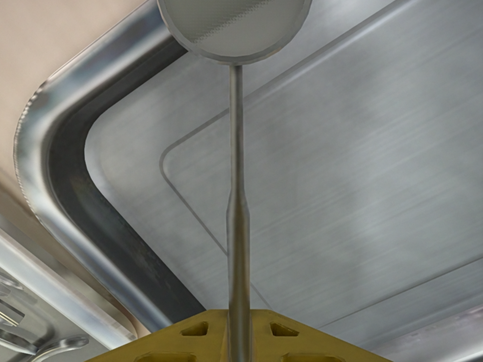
Q1. Am I to the right of the curved steel instrument at (64, 346), meaning I should slide left? Return a boolean.
A1. True

Q2. Measured only along the gripper's pointing direction, how far away from the fingertips is the curved steel instrument at (64, 346)?
A2. 5.8 cm.

Q3. How much up-down offset separates the curved steel instrument at (64, 346) from the TCP's approach line in the tool frame?
A3. Down by 7.8 cm.

